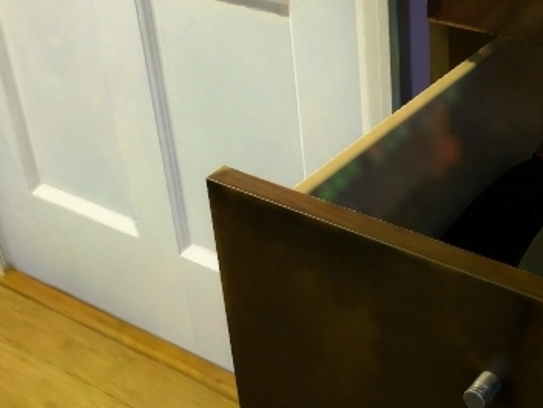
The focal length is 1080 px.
Query: Could you estimate how far pixel 360,384 is from the camera (meters)? Return JSON.
Result: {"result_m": 0.6}
Query: What depth would a depth sensor at the camera report for pixel 64,308 (meters)? Return JSON.
Result: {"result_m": 2.1}
Query: Let me know the depth of pixel 492,53. [meters] Return JSON.
Result: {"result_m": 0.7}
Query: quick q: pixel 148,176 under 3m from the cam? Return JSON.
Result: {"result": true}
